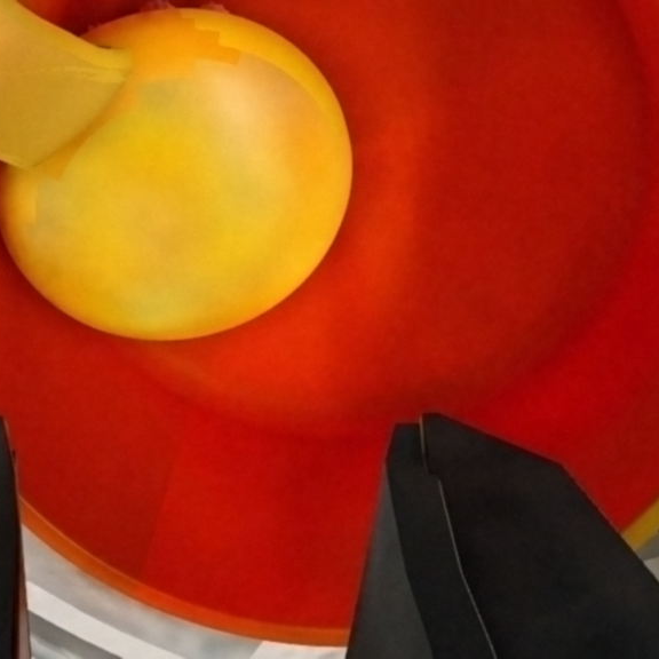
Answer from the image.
Moving straight along its axis, the tool tip reaches the level of pixel 77,451 after 5.2 centimetres.
Pixel 609,371 lies roughly 7.6 centimetres from the fingertips.
The alignment correction needed for pixel 114,147 in the end effector's frame is 0.8 centimetres to the left and 1.0 centimetres up.
The distance between the lens and pixel 114,147 is 12.9 centimetres.
The left/right displacement of pixel 77,451 relative to the tool tip is 1.3 centimetres to the left.
